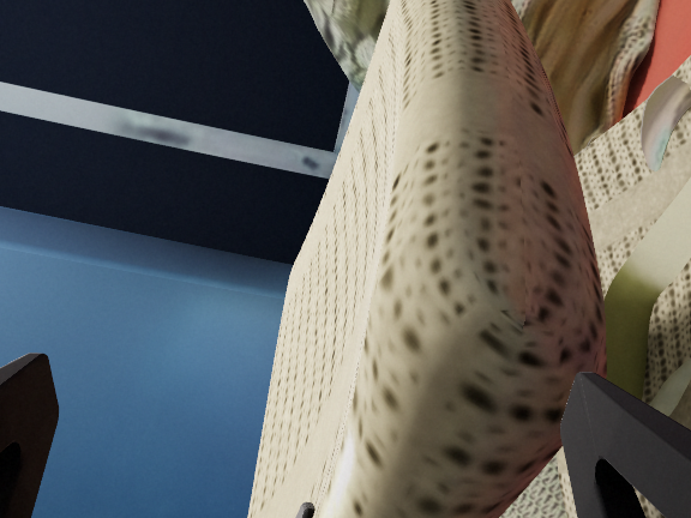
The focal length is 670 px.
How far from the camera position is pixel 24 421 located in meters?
0.103

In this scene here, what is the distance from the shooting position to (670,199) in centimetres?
55.7

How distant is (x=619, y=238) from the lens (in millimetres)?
602

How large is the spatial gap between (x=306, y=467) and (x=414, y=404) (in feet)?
0.464

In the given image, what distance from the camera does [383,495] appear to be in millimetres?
161

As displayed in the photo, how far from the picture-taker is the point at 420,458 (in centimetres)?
15.4

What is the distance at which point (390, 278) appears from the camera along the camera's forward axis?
15.2 centimetres

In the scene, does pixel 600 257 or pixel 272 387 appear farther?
pixel 600 257

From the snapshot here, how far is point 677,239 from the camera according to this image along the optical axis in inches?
21.02

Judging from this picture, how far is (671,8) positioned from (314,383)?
2.203 ft

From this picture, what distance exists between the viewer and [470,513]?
16.3 centimetres

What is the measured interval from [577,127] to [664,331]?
373mm

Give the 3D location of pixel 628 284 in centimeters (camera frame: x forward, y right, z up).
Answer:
(55.1, 23.1, -2.1)

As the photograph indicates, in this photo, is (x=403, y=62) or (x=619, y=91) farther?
(x=619, y=91)

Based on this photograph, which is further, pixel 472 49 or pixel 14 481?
pixel 472 49

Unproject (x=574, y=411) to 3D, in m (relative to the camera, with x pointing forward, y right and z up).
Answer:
(0.115, 0.039, -0.026)

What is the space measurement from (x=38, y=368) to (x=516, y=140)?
12.7 centimetres
